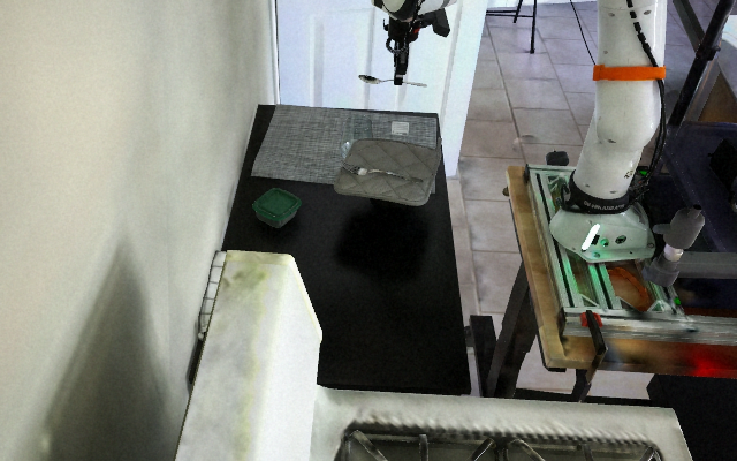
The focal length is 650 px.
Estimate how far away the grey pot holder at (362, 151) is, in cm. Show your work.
True size ≈ 20.7 cm
Opposite edges: (345, 158), (436, 173)
Size in pixels = √((436 − 345)² + (173 − 158)²) = 92 px
Distance = focal length × true size ÷ size in pixels = 650 × 20.7 ÷ 92 = 146.2 cm
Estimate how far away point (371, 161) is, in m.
1.44
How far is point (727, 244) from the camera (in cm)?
127.8
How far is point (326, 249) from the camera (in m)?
1.40
